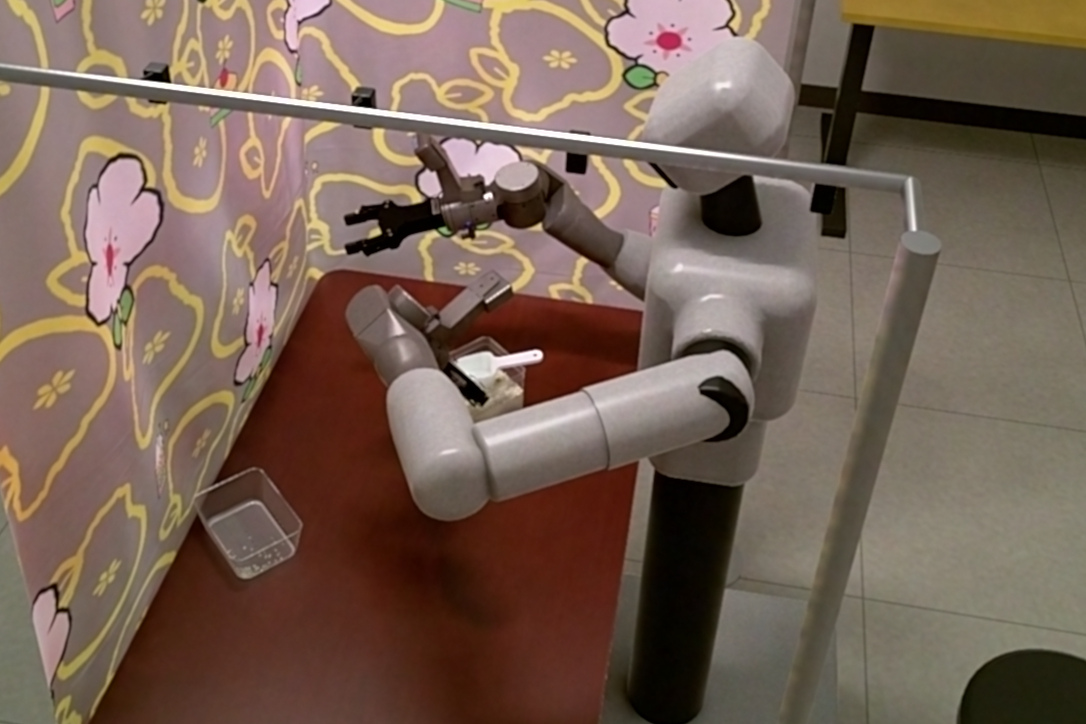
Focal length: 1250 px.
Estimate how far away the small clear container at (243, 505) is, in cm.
163.6
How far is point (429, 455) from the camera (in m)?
1.263
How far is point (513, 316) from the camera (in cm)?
212.9
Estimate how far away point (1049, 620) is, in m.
2.552
